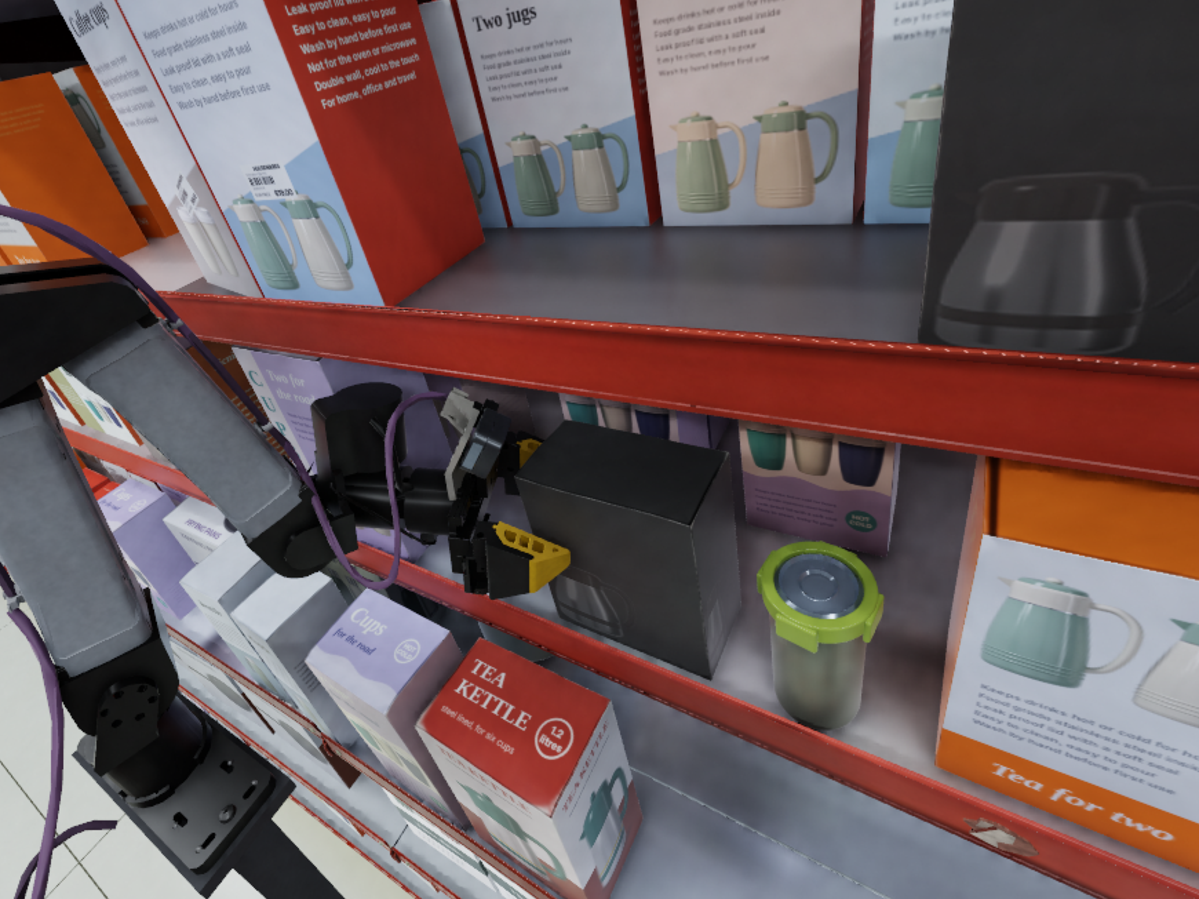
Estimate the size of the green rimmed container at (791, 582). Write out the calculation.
True size ≈ 13.4 cm
Edge pixels: (812, 542), (842, 726)
Size in pixels = sqrt((842 - 812)^2 + (726 - 542)^2) = 186 px
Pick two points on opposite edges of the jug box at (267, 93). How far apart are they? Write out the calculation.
True size ≈ 19.3 cm
Edge pixels: (184, 135), (421, 18)
Size in pixels = sqrt((421 - 184)^2 + (135 - 18)^2) = 264 px
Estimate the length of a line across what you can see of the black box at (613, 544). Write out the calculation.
True size ≈ 17.2 cm
Edge pixels: (530, 527), (738, 570)
Size in pixels = sqrt((738 - 530)^2 + (570 - 527)^2) = 212 px
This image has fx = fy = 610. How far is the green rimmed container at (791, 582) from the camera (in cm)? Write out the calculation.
Depth = focal length * true size / size in pixels = 610 * 13.4 / 186 = 43.9 cm
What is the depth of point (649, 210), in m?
0.481
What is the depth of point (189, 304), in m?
0.535
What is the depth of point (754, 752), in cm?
74.3
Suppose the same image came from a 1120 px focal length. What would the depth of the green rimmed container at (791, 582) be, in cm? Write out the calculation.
Depth = focal length * true size / size in pixels = 1120 * 13.4 / 186 = 80.7 cm
